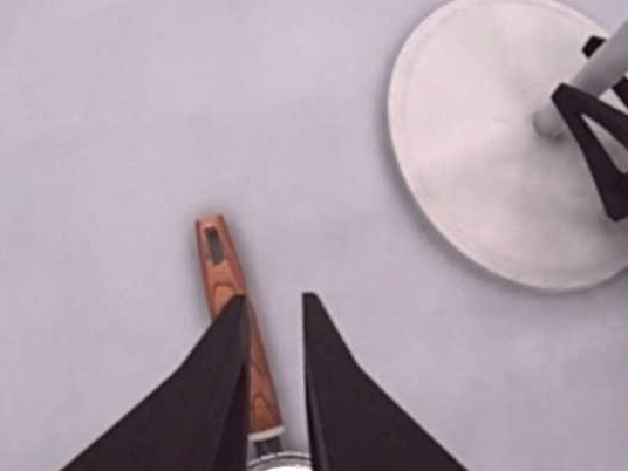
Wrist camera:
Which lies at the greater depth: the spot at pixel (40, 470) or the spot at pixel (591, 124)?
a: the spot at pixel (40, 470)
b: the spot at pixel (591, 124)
b
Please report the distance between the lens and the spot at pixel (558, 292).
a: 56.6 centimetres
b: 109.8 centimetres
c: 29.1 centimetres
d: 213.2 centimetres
c
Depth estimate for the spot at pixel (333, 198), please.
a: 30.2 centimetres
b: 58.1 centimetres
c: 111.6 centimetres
a
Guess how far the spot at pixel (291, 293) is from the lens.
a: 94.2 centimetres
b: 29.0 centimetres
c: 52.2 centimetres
b
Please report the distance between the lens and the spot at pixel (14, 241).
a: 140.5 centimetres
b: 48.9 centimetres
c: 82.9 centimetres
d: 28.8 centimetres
d
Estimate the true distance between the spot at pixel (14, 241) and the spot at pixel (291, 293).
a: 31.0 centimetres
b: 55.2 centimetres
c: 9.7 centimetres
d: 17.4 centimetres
d
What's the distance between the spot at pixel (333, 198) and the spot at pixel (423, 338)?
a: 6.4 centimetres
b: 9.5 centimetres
b
